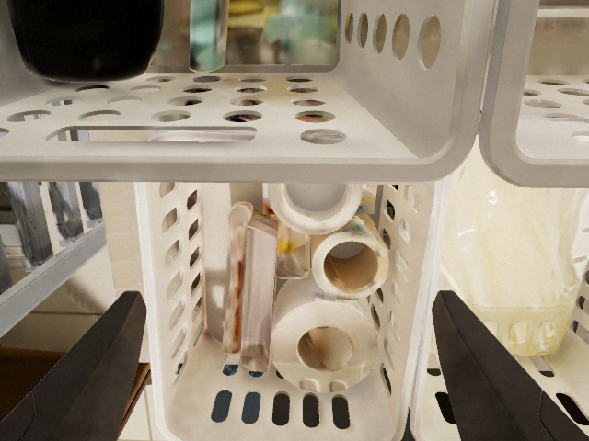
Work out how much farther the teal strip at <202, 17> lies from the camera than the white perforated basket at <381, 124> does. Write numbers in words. Three centimetres.
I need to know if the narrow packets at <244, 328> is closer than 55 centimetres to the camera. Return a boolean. True
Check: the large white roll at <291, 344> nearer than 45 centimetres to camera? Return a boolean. True
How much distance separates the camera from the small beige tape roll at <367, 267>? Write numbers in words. Twenty-three centimetres.
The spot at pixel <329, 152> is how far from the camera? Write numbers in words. Twelve centimetres.
